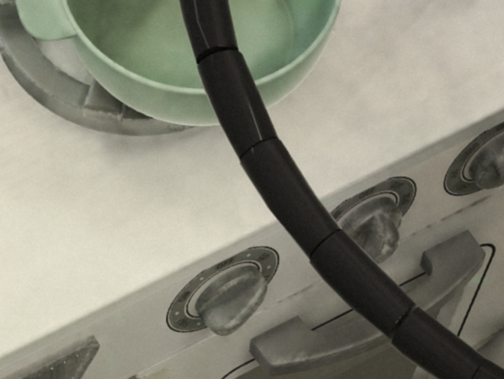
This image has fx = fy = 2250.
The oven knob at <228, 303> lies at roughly forty inches from the camera.
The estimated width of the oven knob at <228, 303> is one inch.
